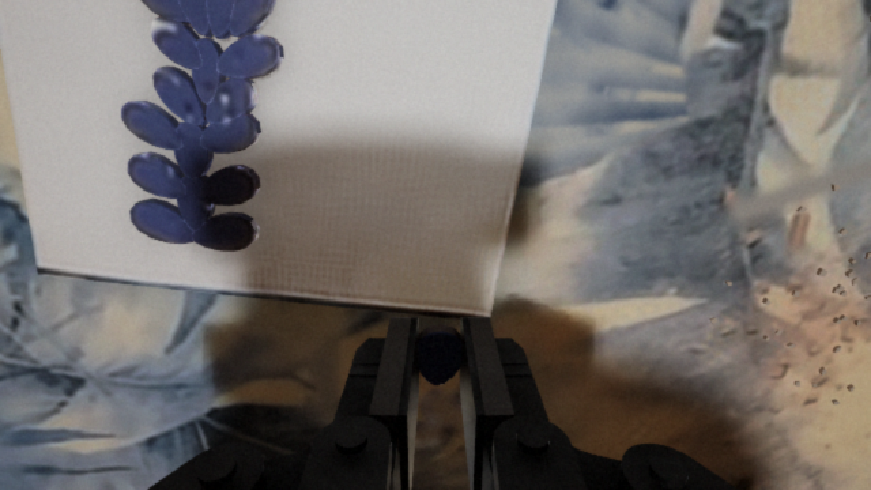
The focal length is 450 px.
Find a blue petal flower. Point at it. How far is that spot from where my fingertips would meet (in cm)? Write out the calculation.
Where the fingertips would meet: pixel (439, 366), depth: about 10.8 cm
Blue petal flower: pixel (229, 102), depth: about 12.4 cm
Ahead = object depth - fingertip depth = 12.4 - 10.8 = 1.6 cm
Right of the fingertips: about -5.7 cm
Down from the fingertips: about -6.8 cm
Distance = sqrt(ahead^2 + right^2 + down^2) = sqrt(1.6^2 + (-5.7)^2 + (-6.8)^2) = 9.0 cm
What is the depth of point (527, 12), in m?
0.122
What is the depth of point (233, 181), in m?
0.131
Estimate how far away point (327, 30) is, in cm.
12.3
